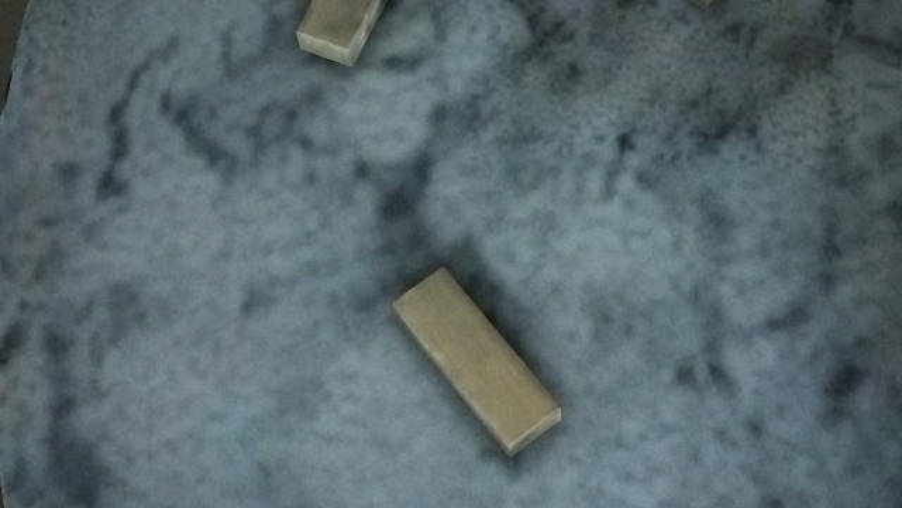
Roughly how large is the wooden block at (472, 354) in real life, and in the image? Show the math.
True size ≈ 7.7 cm
Endpoints: (416, 285), (538, 435)
Apparent size = √((538 − 416)² + (435 − 285)²) = 193 px
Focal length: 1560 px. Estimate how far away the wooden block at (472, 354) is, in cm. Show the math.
Distance from the camera = focal length × true size / apparent size = 1560 × 7.7 / 193 = 62.2 cm
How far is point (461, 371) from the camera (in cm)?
60.0
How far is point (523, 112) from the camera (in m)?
0.662
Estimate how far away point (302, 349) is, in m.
0.625
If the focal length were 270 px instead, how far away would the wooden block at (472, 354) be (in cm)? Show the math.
Distance from the camera = focal length × true size / apparent size = 270 × 7.7 / 193 = 10.8 cm
